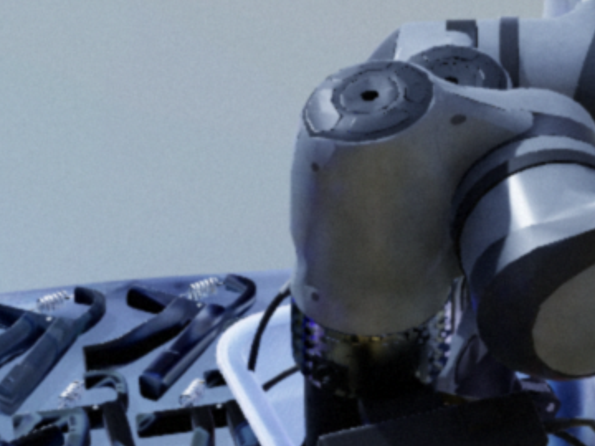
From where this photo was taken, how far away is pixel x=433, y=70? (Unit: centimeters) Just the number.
244

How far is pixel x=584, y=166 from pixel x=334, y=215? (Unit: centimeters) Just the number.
13

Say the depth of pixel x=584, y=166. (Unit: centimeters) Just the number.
216

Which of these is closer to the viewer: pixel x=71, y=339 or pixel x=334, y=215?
pixel x=334, y=215

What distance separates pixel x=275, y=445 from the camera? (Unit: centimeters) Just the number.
253

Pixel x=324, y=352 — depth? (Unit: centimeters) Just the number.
222

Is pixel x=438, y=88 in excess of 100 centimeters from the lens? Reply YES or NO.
YES.

